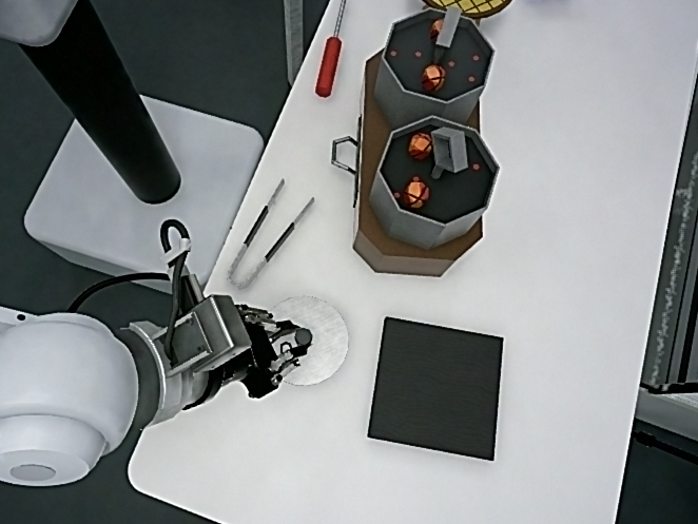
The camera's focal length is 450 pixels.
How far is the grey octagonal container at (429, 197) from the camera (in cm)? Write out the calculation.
Actual span ≈ 15.0 cm
Edge pixels: (414, 244), (454, 122)
Apparent span = √((454 - 414)² + (244 - 122)²) = 128 px
Distance from the camera = focal length · actual span / apparent span = 450 · 15.0 / 128 = 52.7 cm
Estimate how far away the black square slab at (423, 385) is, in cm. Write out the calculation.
Actual span ≈ 16.1 cm
Edge pixels: (375, 377), (498, 399)
Apparent span = √((498 - 375)² + (399 - 377)²) = 125 px
Distance from the camera = focal length · actual span / apparent span = 450 · 16.1 / 125 = 58.0 cm
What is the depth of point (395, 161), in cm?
53.2
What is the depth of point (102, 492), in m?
1.231
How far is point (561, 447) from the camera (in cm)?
58.4
